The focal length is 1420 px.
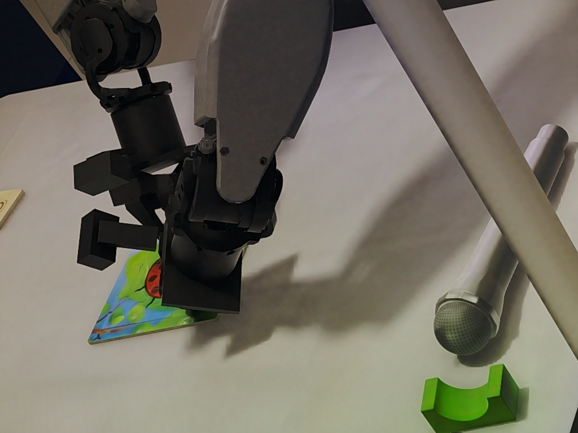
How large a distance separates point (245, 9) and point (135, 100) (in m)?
0.254

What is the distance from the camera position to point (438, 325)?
3.401 feet

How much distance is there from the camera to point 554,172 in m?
1.139

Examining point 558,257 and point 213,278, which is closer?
point 558,257

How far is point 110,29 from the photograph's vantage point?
49.81 inches

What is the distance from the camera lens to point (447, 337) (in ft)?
3.387

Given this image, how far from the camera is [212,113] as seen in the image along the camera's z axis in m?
1.043

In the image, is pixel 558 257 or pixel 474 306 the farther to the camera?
pixel 474 306

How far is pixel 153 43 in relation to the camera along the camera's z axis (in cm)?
130.2

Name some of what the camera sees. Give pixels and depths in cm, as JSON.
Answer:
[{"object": "silver microphone", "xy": [477, 304], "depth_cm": 103.1}, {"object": "wooden insect peg puzzle board", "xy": [13, 197], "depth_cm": 161.1}, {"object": "ladybug puzzle board", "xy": [175, 323], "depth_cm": 127.5}, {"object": "green arch building block", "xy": [487, 408], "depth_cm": 98.4}]

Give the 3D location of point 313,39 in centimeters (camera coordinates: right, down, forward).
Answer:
(1.8, -13.2, 105.6)

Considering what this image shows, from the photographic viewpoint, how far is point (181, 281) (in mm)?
1176

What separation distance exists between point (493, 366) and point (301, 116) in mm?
232

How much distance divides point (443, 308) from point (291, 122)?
17.7 centimetres

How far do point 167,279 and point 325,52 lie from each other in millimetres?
246

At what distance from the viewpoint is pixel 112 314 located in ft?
4.390

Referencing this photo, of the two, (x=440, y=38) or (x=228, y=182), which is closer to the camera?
(x=440, y=38)

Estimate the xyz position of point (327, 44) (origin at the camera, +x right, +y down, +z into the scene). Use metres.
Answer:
(0.028, -0.129, 1.059)
